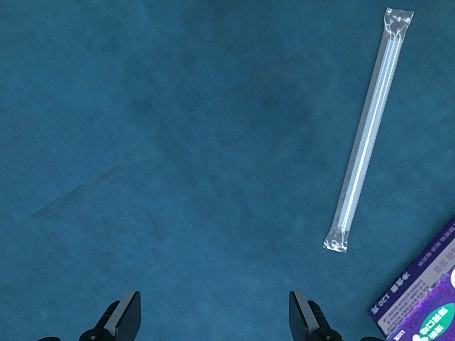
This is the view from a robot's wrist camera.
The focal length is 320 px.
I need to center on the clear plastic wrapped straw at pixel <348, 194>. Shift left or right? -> I'm going with right.
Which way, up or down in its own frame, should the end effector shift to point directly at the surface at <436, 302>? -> For pointing at the surface at <436, 302>, the required vertical shift in the gripper's own frame is down.
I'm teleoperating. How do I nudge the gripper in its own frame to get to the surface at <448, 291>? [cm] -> The TCP reaches the surface at <448, 291> after a tool-frame translation of 21.0 centimetres to the right, 4.6 centimetres down and 10.1 centimetres forward.
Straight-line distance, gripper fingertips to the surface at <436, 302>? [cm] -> Distance is 23.2 centimetres.
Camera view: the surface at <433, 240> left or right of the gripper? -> The surface at <433, 240>? right.
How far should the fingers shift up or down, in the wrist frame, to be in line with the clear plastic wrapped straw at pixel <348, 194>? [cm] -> 4.1 centimetres up.
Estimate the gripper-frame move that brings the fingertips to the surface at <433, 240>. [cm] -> The TCP reaches the surface at <433, 240> after a tool-frame translation of 21.7 centimetres to the right, 1.0 centimetres down and 13.8 centimetres forward.
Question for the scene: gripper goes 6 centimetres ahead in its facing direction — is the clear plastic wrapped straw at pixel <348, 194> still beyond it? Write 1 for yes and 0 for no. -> 1
